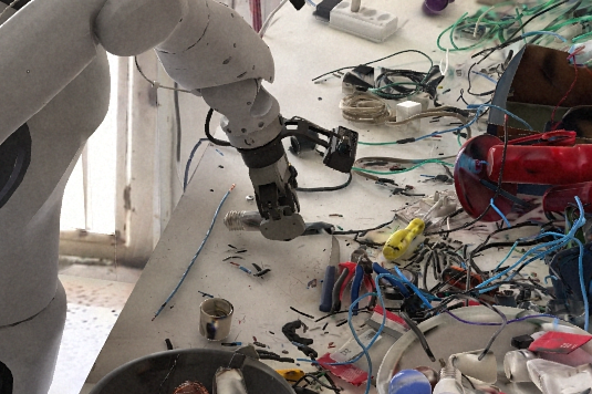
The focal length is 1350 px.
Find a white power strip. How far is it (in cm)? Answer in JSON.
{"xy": [382, 22], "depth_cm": 255.1}
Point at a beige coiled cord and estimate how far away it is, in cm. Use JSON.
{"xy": [362, 101], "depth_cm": 226.4}
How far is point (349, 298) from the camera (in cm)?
178.0
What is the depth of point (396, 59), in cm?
247.2
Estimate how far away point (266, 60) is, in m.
1.680
